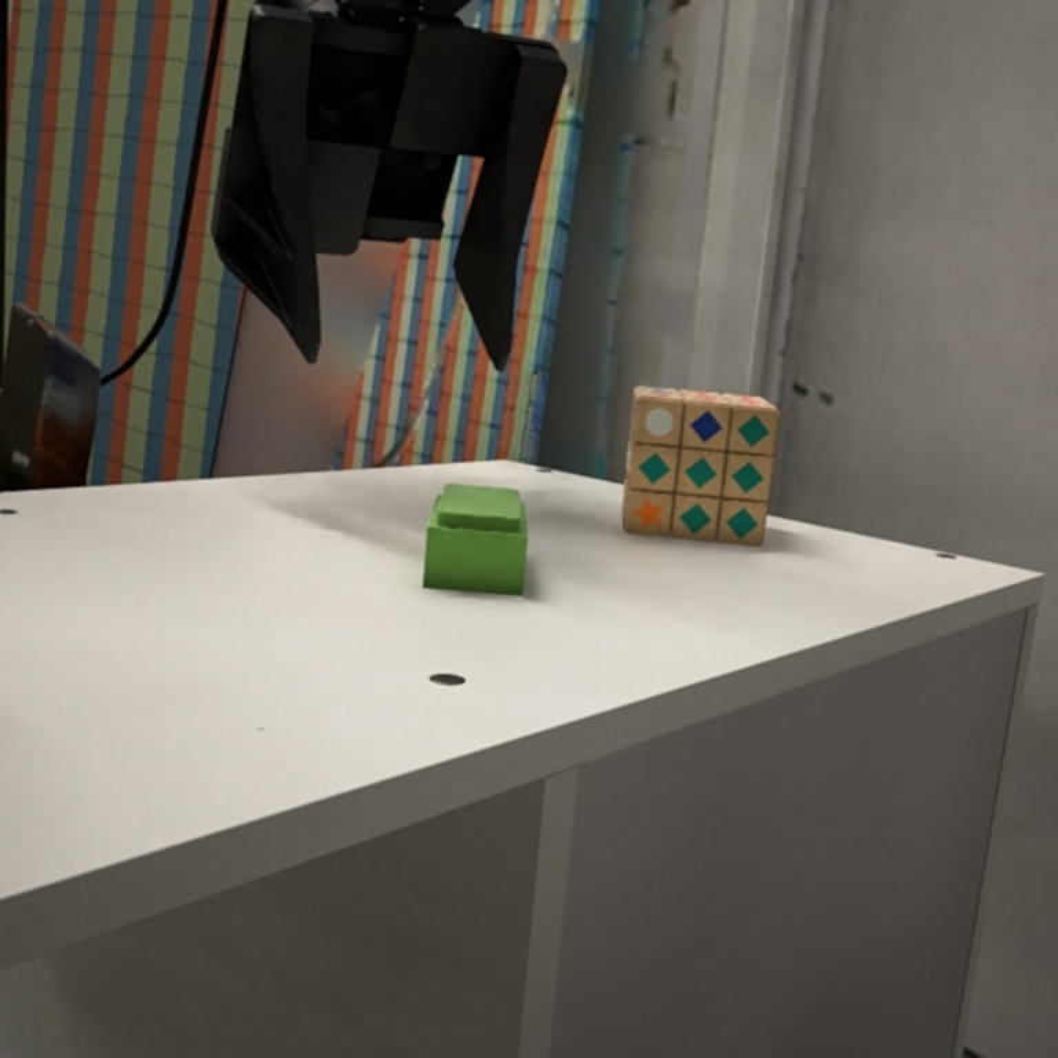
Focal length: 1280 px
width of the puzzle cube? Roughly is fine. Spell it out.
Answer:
six centimetres
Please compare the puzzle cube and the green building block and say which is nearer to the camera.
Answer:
the green building block
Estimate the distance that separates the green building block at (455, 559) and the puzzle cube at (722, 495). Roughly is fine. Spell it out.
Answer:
sixteen centimetres
